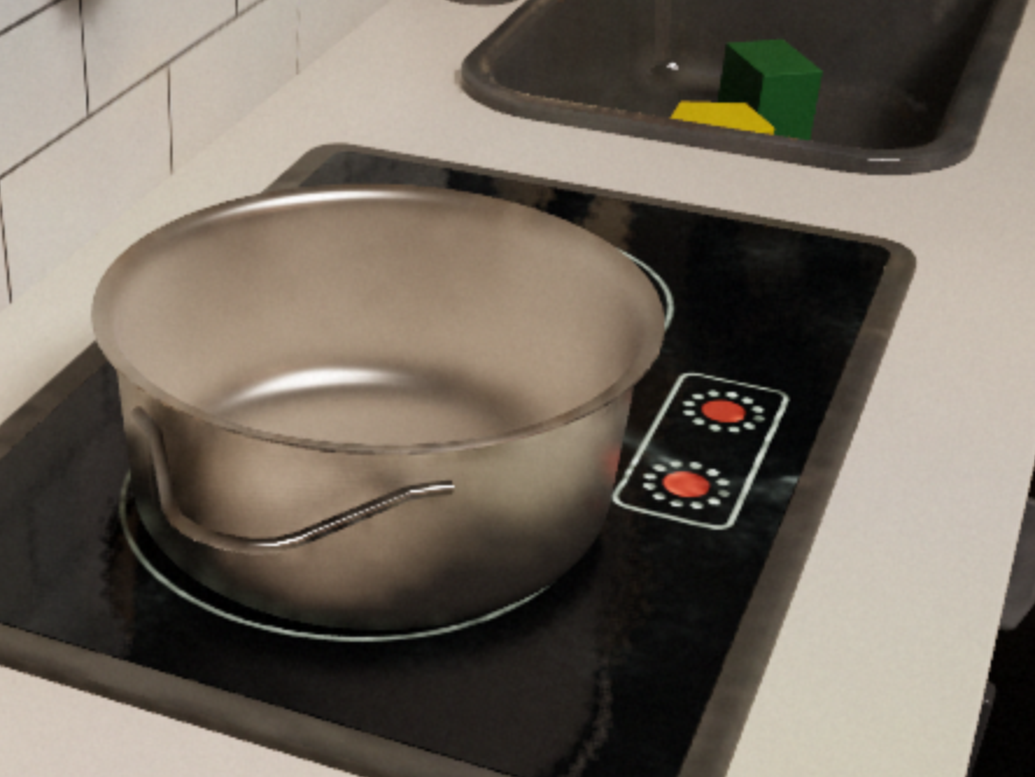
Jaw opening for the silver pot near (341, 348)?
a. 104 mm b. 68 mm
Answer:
a. 104 mm
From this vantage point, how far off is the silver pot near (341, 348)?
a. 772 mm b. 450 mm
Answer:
b. 450 mm
